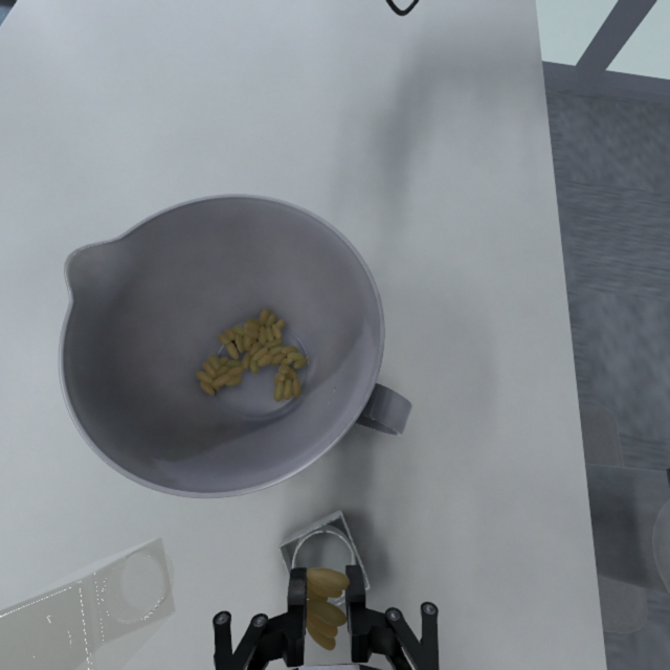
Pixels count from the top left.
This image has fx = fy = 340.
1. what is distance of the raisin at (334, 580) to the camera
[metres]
Roughly 0.155 m
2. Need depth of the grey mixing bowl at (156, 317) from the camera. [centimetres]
Roughly 29.9 cm
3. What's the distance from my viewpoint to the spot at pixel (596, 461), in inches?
Roughly 31.0 in
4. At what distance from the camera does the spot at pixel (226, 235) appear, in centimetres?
Roughly 28.7 cm
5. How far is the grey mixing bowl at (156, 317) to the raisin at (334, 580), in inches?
Roughly 9.7 in
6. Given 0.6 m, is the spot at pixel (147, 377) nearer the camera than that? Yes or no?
Yes
